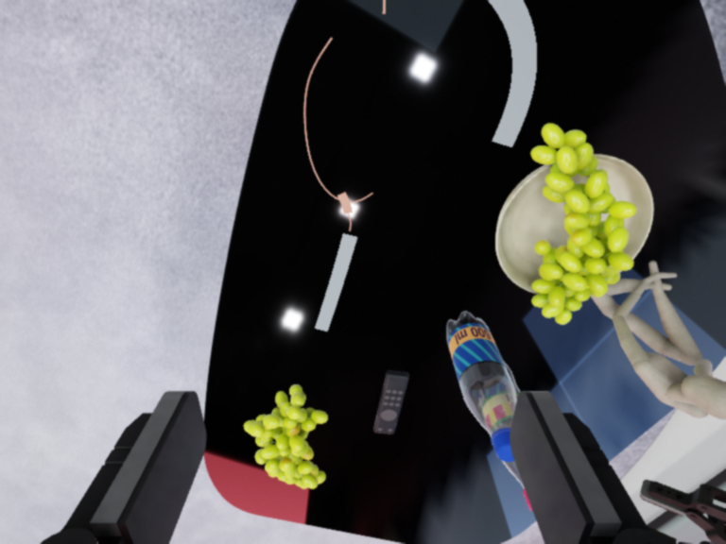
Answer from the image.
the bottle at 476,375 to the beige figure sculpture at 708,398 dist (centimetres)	23.7
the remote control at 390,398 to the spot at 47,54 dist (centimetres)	89.6
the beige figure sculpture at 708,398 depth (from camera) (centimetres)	45.7
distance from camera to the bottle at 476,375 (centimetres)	52.7
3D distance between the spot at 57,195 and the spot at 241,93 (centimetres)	47.9
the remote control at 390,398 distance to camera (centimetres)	72.0
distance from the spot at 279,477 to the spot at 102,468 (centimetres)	69.3
